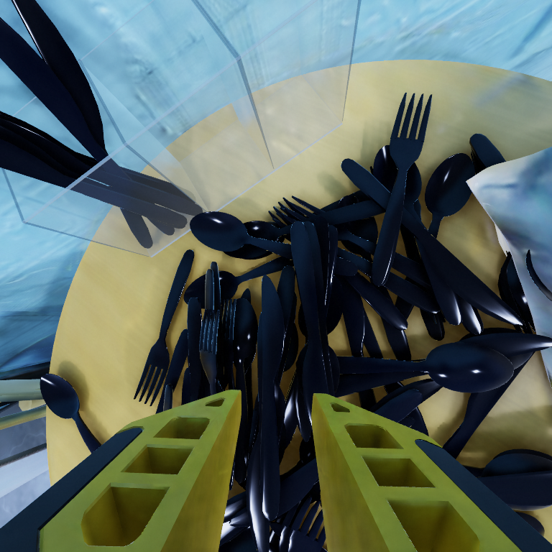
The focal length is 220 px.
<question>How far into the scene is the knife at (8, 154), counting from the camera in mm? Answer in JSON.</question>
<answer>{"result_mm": 129}</answer>
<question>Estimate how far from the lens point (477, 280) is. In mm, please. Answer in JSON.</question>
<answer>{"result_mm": 150}</answer>
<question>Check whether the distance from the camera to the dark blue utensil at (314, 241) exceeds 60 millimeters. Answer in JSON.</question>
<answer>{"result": true}</answer>
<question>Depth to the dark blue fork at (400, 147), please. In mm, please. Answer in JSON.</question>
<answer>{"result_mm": 168}</answer>
